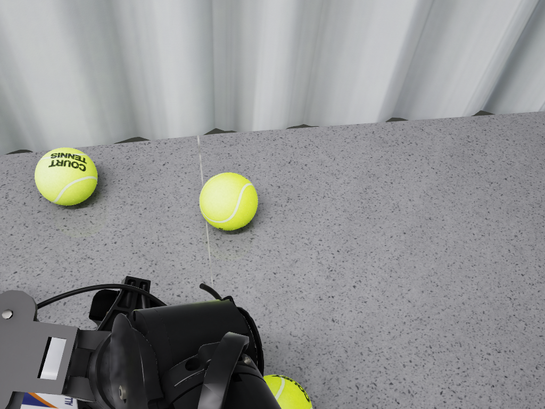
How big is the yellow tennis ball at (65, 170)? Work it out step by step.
Physical size ~ 6.6 cm
Endpoints: (65, 147), (65, 205)
Apparent size = 205 - 147 = 58 px
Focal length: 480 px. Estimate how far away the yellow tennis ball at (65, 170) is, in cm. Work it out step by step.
Distance from the camera = focal length * physical size / apparent size = 480 * 6.6 / 58 = 54.6 cm
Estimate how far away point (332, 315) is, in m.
0.517
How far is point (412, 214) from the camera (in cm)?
61.0
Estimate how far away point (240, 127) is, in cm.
69.0
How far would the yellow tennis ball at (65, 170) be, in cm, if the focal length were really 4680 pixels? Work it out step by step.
Distance from the camera = focal length * physical size / apparent size = 4680 * 6.6 / 58 = 532.6 cm
